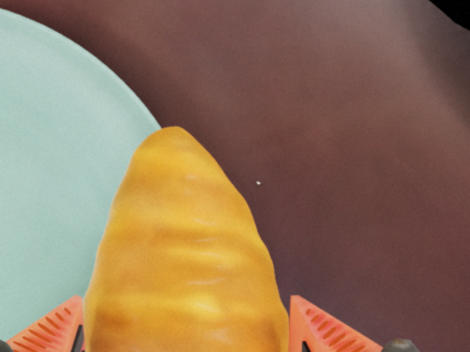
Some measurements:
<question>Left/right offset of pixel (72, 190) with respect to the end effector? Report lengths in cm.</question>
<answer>Around 4.8 cm left.</answer>
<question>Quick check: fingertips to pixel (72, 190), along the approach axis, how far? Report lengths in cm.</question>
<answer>It's 8.7 cm.</answer>
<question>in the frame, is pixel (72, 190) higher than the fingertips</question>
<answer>Yes.</answer>
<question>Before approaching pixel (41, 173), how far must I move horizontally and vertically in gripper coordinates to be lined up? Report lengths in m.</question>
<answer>You'd move 0.062 m left and 0.030 m up.</answer>
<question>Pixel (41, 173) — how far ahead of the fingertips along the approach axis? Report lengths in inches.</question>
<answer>Looks like 3.6 in.</answer>
